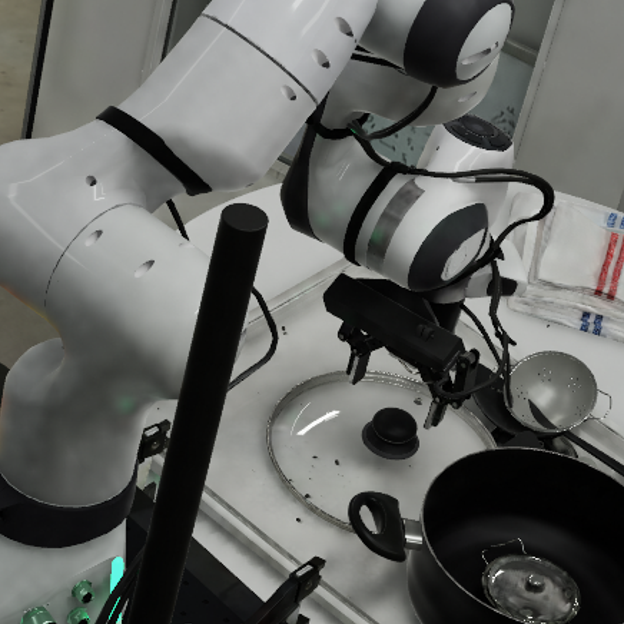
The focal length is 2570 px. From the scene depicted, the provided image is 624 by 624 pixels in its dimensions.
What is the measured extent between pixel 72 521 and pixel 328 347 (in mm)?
794

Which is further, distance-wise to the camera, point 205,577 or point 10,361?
point 10,361

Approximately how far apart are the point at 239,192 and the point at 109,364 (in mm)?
1928

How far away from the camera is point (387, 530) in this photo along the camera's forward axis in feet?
7.80

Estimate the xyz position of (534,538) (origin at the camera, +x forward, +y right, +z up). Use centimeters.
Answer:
(256.1, 22.2, -22.6)

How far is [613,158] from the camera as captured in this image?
3.41 metres

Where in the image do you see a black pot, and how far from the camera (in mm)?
(461,517), 2543 mm

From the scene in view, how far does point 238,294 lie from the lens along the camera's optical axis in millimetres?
1465

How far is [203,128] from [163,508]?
37.6cm

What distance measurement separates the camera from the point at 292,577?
2169 mm

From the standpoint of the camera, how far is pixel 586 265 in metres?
2.88

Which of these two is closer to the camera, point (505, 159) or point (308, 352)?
point (505, 159)

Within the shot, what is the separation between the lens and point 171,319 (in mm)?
1812

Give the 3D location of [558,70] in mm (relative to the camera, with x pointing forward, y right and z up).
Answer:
(3388, 326, 319)

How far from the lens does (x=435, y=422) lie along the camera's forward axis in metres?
2.53

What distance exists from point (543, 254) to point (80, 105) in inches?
45.57

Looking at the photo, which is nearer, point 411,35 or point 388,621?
point 411,35

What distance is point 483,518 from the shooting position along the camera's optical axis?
2.56 metres

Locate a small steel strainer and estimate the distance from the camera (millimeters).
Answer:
(563, 414), 2708 millimeters
